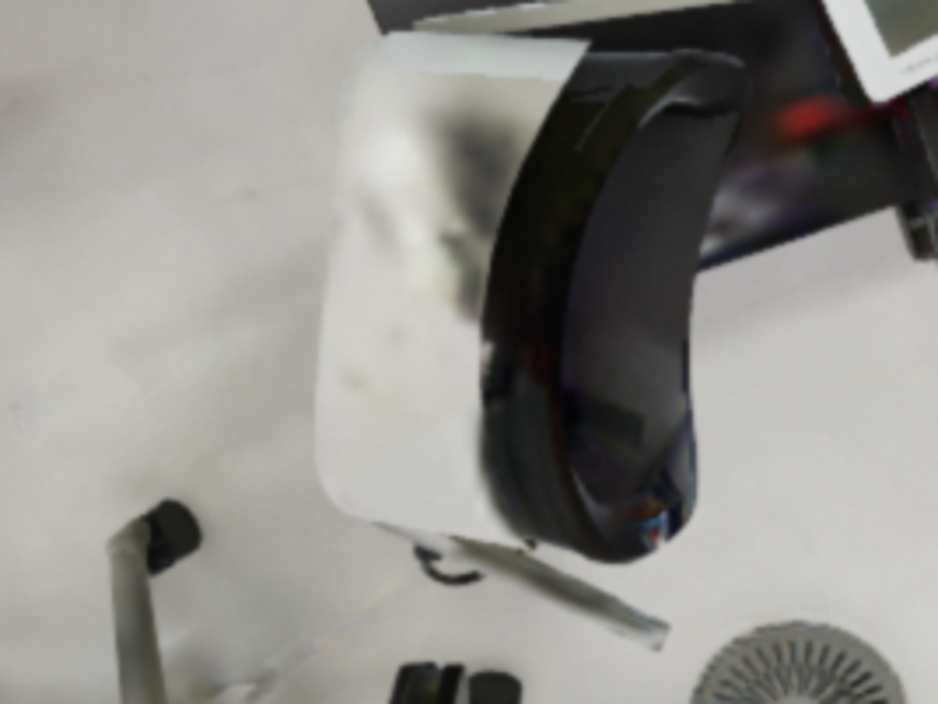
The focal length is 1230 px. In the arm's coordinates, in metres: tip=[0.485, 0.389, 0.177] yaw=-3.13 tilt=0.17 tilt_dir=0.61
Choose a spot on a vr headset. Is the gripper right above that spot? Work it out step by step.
Vr headset: at (561, 159)
Going straight down, the gripper lands at: (746, 248)
Error right in the image: about -0.052 m
Error up in the image: about 0.045 m
Image right, in the arm's axes = (cos(yaw), sin(yaw)) = (cos(-3.13), sin(-3.13)) = (-1.000, -0.012)
Image up, in the arm's axes = (-sin(yaw), cos(yaw)) = (0.012, -1.000)
Move = error right * image right + error up * image up = -0.052 * (-1.000, -0.012) + 0.045 * (0.012, -1.000) = (0.053, -0.044) m
New position = tip + move = (0.485, 0.389) + (0.053, -0.044) = (0.538, 0.345) m
Distance to move = sqrt(0.053^2 + (-0.044)^2) = 0.069 m
Lined up (within 0.02 m)? 0.069 >= 0.02, so no
